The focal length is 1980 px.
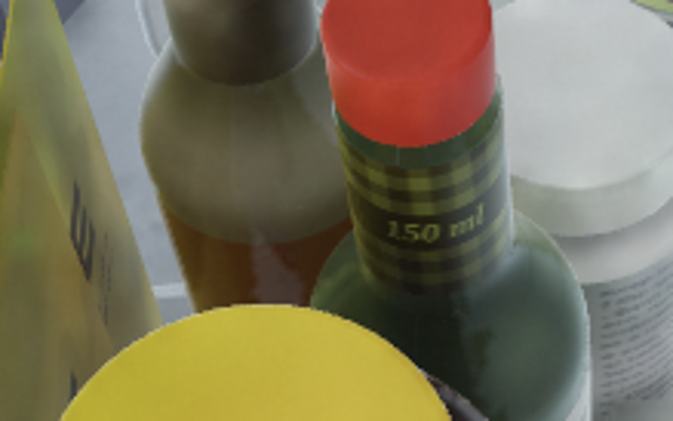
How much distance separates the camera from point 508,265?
1.035 feet

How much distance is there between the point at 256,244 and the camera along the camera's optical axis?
0.364 m

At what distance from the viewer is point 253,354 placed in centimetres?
26.7

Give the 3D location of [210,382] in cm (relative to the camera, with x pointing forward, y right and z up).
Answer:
(26.5, -1.7, -2.3)

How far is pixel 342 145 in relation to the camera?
0.289 m

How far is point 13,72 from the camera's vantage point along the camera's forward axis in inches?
12.59

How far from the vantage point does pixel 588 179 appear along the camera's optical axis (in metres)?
0.353

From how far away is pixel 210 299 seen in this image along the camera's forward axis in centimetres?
39.0

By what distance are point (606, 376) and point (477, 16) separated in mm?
151

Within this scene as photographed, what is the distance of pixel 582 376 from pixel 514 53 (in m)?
0.067

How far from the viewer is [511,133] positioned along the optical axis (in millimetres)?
360

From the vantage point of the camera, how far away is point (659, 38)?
370mm

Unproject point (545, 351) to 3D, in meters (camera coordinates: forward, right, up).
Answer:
(0.324, 0.034, -0.023)

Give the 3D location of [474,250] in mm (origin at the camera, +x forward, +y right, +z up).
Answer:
(302, 21, -6)
